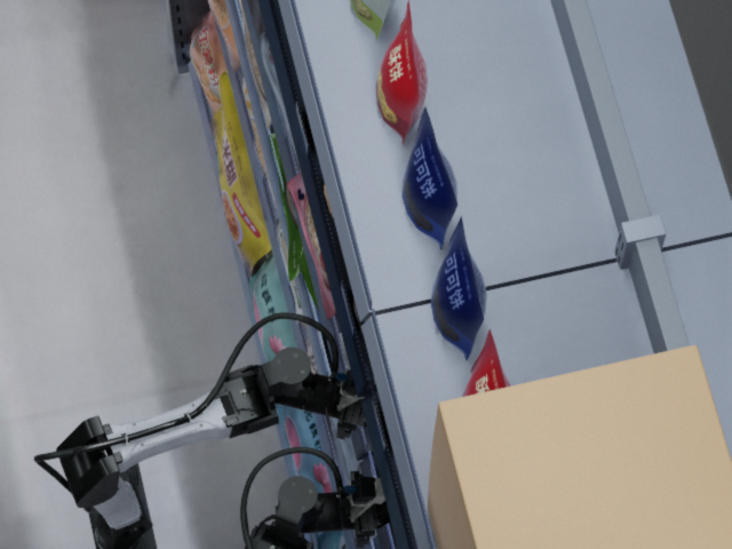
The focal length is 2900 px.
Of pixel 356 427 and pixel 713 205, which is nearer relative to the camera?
pixel 713 205

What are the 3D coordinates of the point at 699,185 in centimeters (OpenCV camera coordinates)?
(44.8, -11.9, 388.9)

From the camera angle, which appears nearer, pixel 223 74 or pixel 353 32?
pixel 353 32

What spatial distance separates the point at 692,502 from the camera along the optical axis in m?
3.29

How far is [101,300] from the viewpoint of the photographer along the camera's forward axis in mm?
5640

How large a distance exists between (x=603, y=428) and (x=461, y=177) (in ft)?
2.17

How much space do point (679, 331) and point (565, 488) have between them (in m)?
0.49

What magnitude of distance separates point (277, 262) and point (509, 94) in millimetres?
1357

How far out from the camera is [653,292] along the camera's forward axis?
3.74 metres

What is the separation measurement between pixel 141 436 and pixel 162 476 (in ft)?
4.40

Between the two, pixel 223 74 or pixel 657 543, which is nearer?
pixel 657 543

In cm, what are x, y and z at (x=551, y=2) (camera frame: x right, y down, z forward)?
(25.5, -37.3, 398.1)

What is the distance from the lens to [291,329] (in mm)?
5308

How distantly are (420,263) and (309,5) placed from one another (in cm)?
41.0

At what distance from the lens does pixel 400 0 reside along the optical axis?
156.90 inches

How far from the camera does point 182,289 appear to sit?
564.9 cm

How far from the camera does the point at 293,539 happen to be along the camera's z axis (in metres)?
4.21

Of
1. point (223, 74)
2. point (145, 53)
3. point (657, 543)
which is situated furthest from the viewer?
point (145, 53)

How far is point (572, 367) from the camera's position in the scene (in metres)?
3.79

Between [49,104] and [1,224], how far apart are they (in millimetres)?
273

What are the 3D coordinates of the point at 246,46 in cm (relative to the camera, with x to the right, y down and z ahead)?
(-20.4, -38.9, 493.5)

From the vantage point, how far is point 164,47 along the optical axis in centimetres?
584.0

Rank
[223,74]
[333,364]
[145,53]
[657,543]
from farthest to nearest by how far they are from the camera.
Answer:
1. [145,53]
2. [223,74]
3. [333,364]
4. [657,543]
